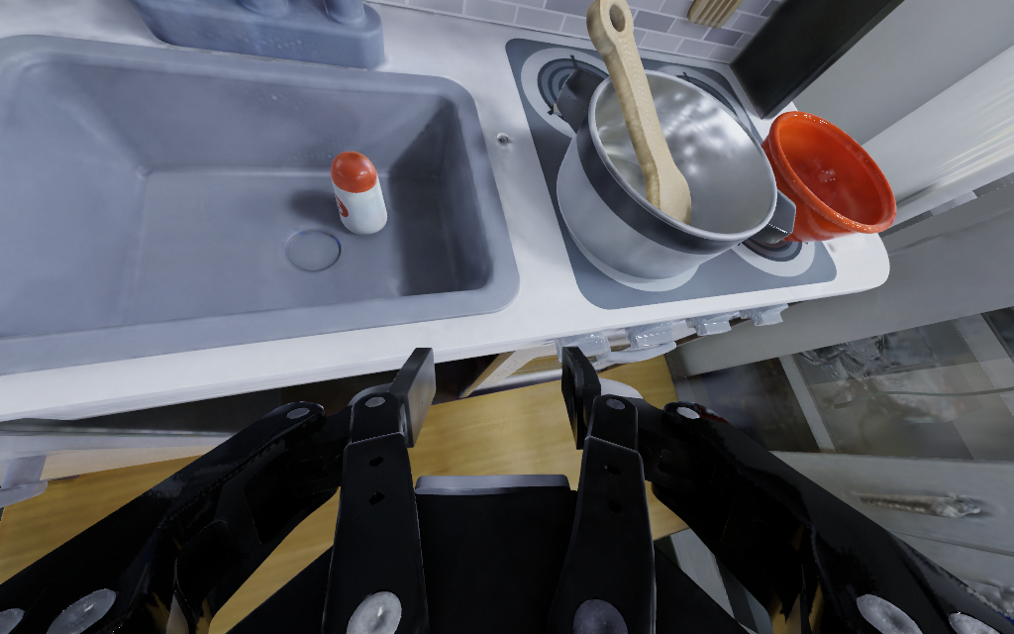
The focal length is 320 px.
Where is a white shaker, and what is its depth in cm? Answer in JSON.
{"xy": [353, 199], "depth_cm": 21.9}
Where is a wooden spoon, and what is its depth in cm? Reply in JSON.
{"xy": [638, 115], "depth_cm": 18.9}
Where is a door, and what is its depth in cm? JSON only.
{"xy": [36, 459], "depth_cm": 20.6}
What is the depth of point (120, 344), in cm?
13.2
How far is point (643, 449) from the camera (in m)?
0.090
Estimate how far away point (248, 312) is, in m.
0.149
